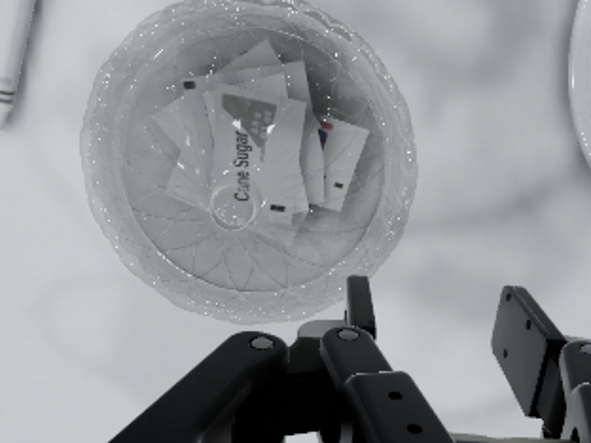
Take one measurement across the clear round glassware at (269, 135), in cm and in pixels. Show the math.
True size ≈ 12.4 cm
Opposite edges: (132, 272), (365, 40)
Size in the image = √((365 − 132)² + (272 − 40)²) = 329 px
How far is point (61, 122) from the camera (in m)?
0.261
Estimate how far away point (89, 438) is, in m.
0.336
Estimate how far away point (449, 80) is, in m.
0.251
